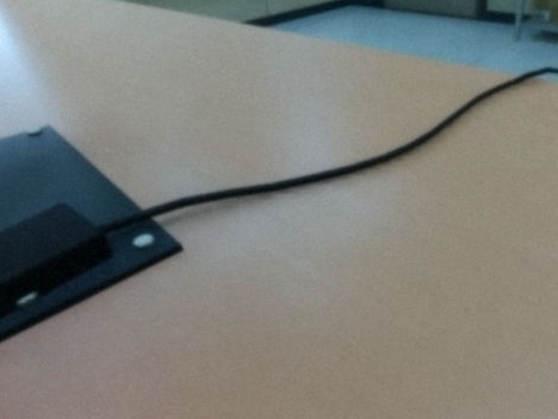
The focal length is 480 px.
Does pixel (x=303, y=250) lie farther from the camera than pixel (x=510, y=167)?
no
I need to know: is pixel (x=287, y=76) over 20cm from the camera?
yes
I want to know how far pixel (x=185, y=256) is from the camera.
Measured from the camera, pixel (x=185, y=256) is 17.0cm away.
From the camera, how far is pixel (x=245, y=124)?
The distance between the lens and pixel (x=245, y=124) is 26.0cm.
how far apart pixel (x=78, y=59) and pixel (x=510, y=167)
Going straight from pixel (x=78, y=59) to pixel (x=510, y=167) covers 35.4cm.
